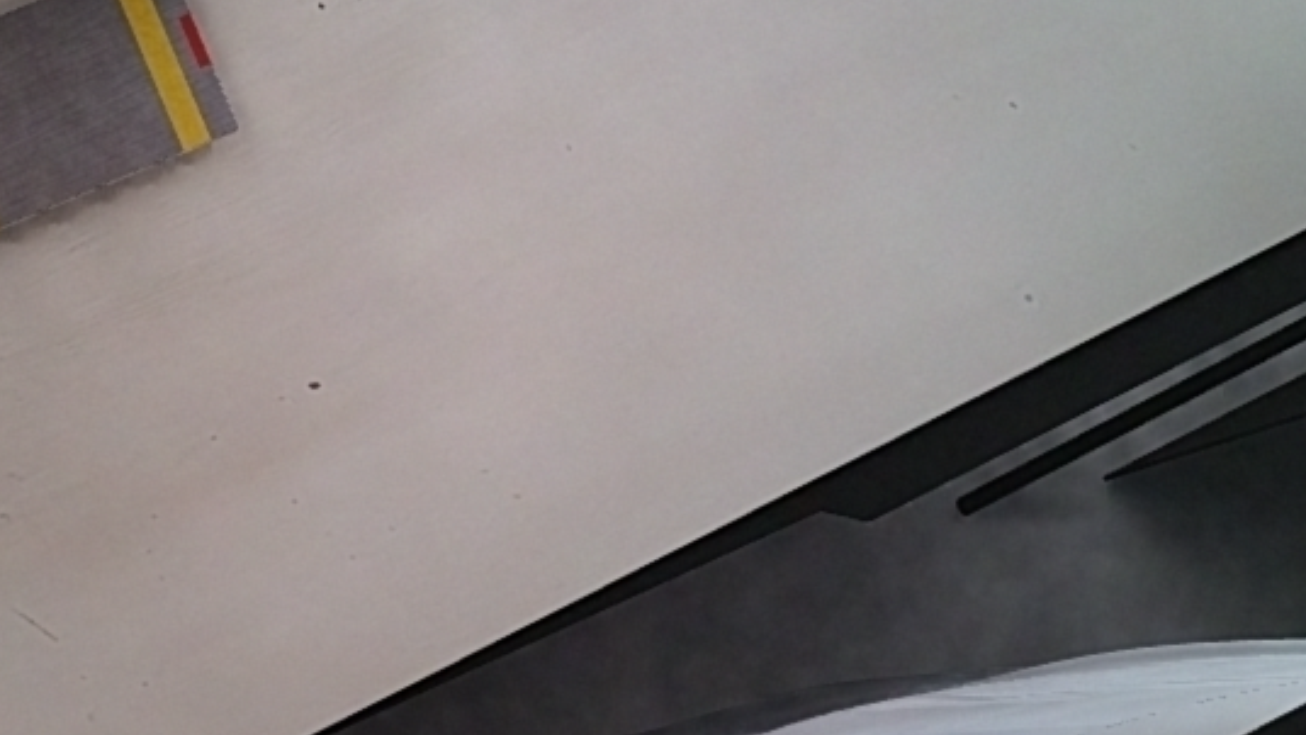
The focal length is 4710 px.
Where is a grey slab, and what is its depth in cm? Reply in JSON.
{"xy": [64, 74], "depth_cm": 288.8}
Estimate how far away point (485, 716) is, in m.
3.672
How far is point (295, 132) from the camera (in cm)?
294.0
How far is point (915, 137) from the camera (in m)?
2.980
